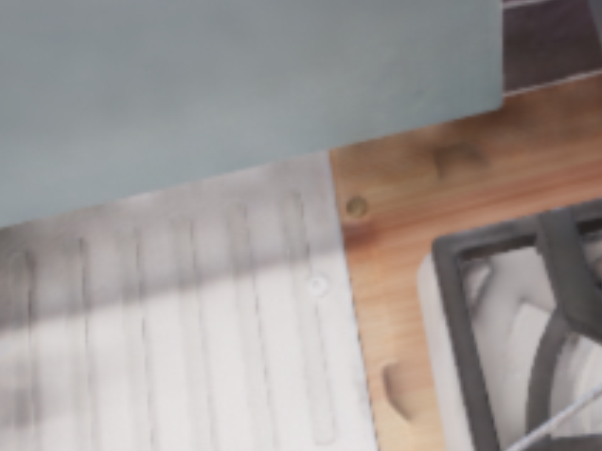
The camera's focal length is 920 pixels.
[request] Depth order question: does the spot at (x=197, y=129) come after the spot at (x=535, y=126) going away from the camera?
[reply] No.
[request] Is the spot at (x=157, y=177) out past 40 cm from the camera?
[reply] No.
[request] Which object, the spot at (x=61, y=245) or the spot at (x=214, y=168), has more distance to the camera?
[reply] The spot at (x=61, y=245).
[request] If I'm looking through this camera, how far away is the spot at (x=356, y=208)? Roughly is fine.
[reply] About 30 cm.
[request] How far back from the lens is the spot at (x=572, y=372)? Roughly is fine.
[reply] About 25 cm.
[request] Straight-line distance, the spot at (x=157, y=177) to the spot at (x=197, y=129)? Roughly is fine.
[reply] About 3 cm.
